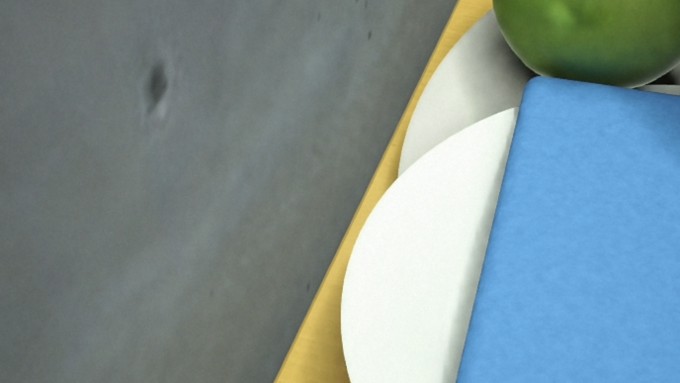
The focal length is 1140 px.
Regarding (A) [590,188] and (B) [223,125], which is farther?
(A) [590,188]

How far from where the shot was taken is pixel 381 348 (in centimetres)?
26.6

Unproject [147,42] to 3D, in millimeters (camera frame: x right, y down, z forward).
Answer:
(-37, -29, 224)

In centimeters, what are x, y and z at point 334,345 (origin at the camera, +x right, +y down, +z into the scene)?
(-0.1, 4.2, 31.5)

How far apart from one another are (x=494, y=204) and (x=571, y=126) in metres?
0.030

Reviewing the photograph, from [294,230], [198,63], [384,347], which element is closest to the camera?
[198,63]

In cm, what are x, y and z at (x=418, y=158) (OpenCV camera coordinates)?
(2.3, -0.9, 33.2)

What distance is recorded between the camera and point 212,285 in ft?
0.889

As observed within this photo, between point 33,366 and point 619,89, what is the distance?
0.184 meters

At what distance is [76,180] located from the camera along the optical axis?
0.692 ft

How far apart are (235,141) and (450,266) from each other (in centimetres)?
6.9

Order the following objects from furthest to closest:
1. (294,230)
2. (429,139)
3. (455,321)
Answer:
(429,139)
(294,230)
(455,321)

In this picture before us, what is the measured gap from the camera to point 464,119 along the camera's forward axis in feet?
1.123

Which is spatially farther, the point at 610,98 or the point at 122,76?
the point at 610,98

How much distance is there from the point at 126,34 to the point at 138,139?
0.88 inches

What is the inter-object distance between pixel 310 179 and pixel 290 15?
2.04 inches

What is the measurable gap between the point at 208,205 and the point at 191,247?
11 mm

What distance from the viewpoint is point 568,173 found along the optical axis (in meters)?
0.295

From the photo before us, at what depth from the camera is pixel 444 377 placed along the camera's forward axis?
0.891ft

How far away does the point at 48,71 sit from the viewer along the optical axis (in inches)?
7.76

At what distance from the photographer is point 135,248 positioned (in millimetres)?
235

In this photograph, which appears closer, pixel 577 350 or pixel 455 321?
pixel 577 350

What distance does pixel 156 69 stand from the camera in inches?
9.02
